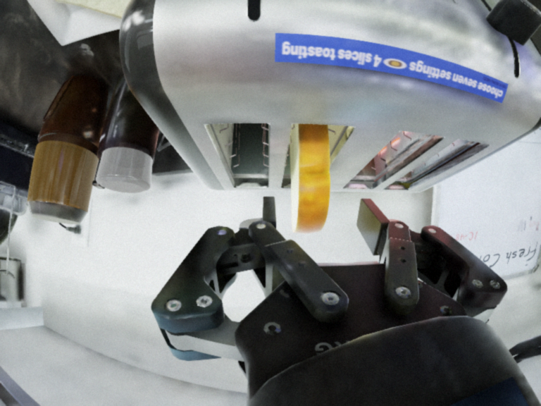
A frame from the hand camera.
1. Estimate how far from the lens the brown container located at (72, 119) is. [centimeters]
about 26.8 centimeters
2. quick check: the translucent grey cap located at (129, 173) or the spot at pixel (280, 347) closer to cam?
the spot at pixel (280, 347)
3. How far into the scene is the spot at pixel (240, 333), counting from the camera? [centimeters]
about 6.9 centimeters
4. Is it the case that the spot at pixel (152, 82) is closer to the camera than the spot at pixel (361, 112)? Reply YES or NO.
YES
